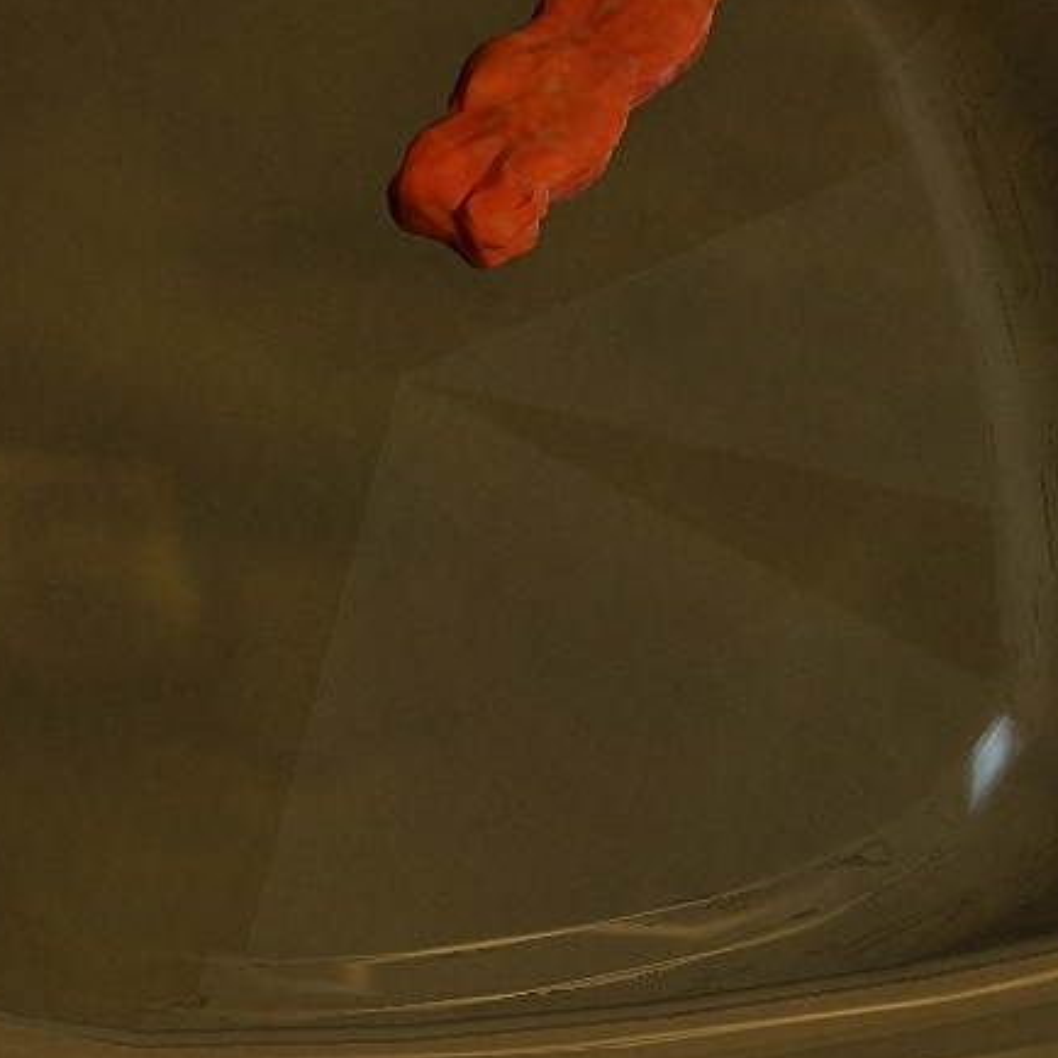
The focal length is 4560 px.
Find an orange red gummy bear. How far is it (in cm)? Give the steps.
Location: (457, 174)
Endpoints: (495, 38), (619, 142)
Size in pixels = √((619 − 495)² + (142 − 38)²) = 162 px
Actual size ≈ 1.2 cm
Depth = focal length × actual size ÷ size in pixels = 4560 × 1.2 ÷ 162 = 33.8 cm
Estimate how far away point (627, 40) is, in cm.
33.3
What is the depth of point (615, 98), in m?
0.331
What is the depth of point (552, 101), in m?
0.330
